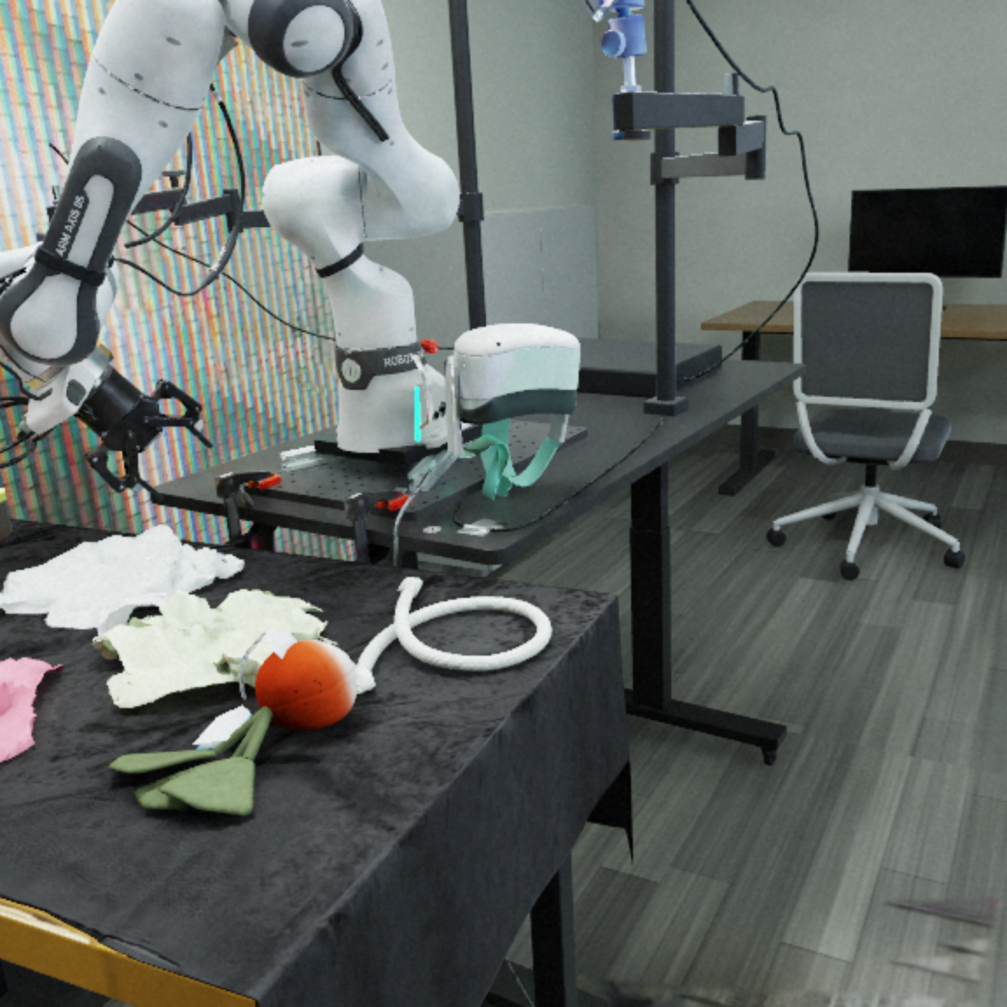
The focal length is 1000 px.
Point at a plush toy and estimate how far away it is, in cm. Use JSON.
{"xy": [301, 673], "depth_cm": 78.1}
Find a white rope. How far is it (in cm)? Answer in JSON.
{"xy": [453, 663], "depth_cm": 89.5}
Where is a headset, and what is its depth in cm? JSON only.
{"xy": [490, 383], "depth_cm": 122.4}
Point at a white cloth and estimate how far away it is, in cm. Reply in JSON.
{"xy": [161, 569], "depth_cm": 108.3}
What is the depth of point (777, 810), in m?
2.128
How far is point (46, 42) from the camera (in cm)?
201.2
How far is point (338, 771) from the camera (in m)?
0.748
